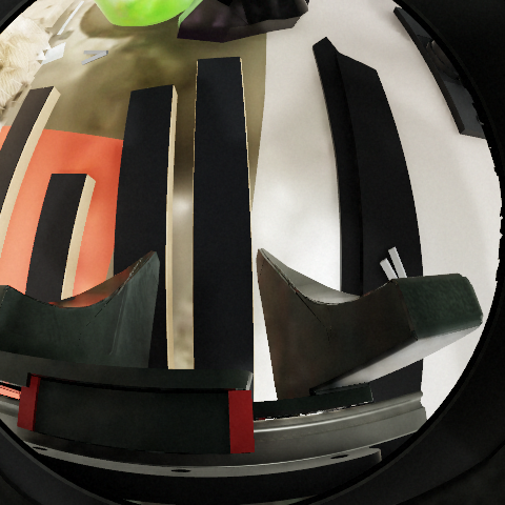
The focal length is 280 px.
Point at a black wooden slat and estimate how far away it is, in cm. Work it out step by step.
Pixel: (226, 133)
Opposite edges: (192, 229), (251, 229)
Size in the image = 251 - 192 = 59 px
Actual size ≈ 3.9 cm
Distance = focal length · actual size / size in the image = 280 · 3.9 / 59 = 18.5 cm
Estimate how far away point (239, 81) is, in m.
0.208
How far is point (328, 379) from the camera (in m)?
0.062
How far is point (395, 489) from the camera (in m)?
0.011
